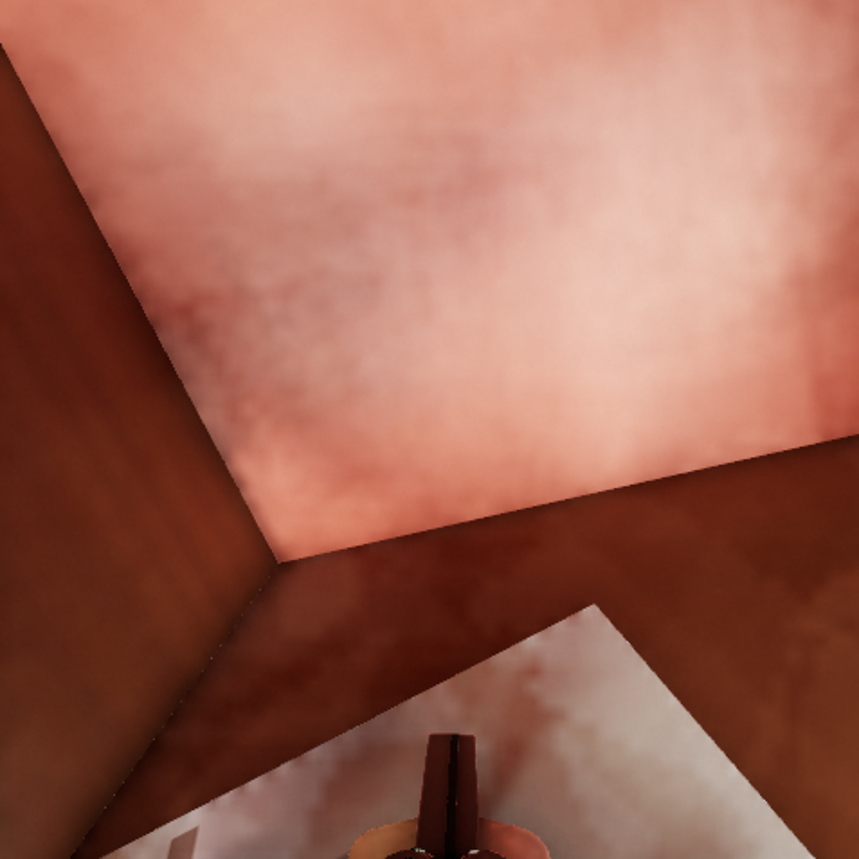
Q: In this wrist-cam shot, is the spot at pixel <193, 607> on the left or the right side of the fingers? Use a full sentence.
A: With the gripper as reference, the spot at pixel <193, 607> sits to the left.
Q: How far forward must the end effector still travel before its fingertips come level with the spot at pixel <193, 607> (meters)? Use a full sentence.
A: The approach depth from the fingertips to the spot at pixel <193, 607> is about 0.098m.
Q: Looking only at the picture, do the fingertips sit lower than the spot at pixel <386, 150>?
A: Yes.
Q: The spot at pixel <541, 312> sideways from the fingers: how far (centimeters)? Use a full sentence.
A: The side-to-side move that centers the gripper on the spot at pixel <541, 312> is 3.4cm right.
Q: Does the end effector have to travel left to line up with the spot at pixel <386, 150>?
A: Yes.
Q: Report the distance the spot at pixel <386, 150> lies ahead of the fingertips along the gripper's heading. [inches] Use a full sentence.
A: The approach depth from the fingertips to the spot at pixel <386, 150> is about 2.8in.
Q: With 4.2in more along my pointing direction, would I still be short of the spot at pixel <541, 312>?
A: No.
